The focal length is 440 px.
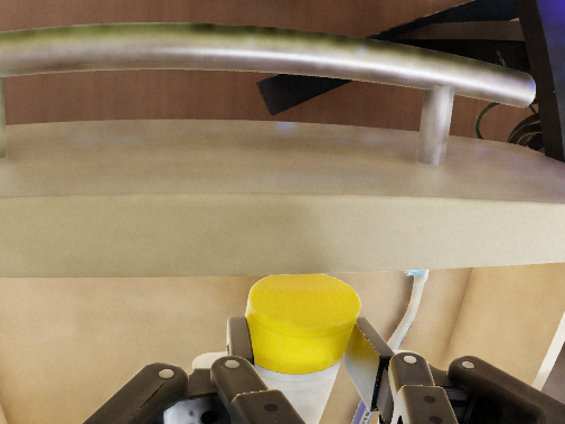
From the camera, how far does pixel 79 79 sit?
0.748 m

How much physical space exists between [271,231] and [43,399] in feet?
0.613

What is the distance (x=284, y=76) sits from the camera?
0.785 metres

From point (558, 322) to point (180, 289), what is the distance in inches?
6.61

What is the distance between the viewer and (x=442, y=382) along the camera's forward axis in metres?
0.122

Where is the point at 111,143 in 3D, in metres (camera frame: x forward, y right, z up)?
(0.120, -0.050, 0.021)

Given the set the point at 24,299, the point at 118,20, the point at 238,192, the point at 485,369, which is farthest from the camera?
the point at 118,20

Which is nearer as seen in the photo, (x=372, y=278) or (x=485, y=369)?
(x=485, y=369)

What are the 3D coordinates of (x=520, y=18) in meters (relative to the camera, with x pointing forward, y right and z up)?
(0.168, 0.110, 0.089)

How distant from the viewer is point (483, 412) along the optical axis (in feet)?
0.388

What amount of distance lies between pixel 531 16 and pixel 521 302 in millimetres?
129

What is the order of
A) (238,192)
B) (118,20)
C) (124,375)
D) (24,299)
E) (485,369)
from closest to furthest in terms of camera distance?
1. (238,192)
2. (485,369)
3. (24,299)
4. (124,375)
5. (118,20)

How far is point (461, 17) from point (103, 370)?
0.933 meters

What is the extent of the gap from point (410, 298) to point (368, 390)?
0.090 m

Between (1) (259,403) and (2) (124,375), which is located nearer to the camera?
(1) (259,403)

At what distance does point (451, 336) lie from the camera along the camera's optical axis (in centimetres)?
23.7

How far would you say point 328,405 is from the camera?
0.763ft

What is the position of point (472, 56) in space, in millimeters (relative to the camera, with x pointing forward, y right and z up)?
(573, 280, 226)

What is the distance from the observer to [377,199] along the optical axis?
88mm

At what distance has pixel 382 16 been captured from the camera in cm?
84.5

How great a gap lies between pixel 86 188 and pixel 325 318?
0.098 metres

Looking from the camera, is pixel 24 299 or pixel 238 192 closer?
pixel 238 192

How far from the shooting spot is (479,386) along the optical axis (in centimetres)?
11.2
